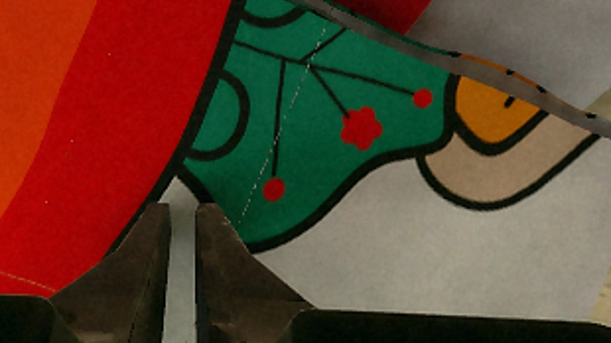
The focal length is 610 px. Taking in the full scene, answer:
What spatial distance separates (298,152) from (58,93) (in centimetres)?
6.2

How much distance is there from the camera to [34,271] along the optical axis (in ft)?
0.481

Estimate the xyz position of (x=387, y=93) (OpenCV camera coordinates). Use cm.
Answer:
(1.9, -2.0, 16.0)

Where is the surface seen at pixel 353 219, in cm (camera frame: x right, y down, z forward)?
(1.1, 1.2, 16.0)

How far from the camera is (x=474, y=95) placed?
6.31 inches

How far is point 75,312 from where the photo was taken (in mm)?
75

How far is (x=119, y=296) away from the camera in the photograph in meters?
0.082

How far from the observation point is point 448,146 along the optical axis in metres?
0.160

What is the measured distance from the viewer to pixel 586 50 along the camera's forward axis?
218 mm

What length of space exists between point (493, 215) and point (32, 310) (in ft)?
0.475

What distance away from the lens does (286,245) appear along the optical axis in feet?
0.518

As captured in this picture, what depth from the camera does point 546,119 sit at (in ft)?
0.536

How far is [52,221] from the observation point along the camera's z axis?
0.147 meters

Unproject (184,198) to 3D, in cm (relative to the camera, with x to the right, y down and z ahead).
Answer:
(-3.1, 0.7, 15.2)
